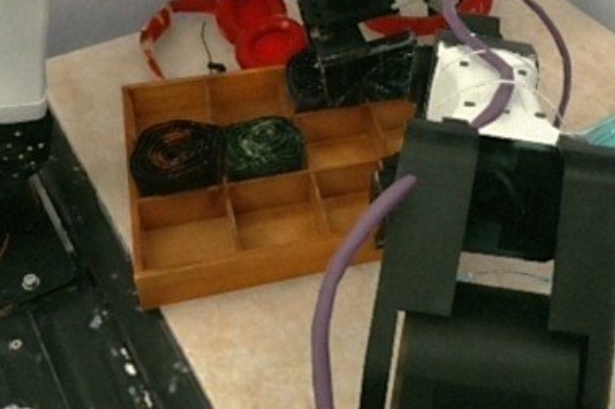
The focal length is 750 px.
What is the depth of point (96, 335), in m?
0.656
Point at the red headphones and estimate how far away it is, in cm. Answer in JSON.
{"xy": [248, 18], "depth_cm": 96.8}
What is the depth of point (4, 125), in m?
0.612
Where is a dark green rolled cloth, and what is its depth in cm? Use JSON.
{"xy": [253, 138], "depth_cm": 75.8}
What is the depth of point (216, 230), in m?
0.747
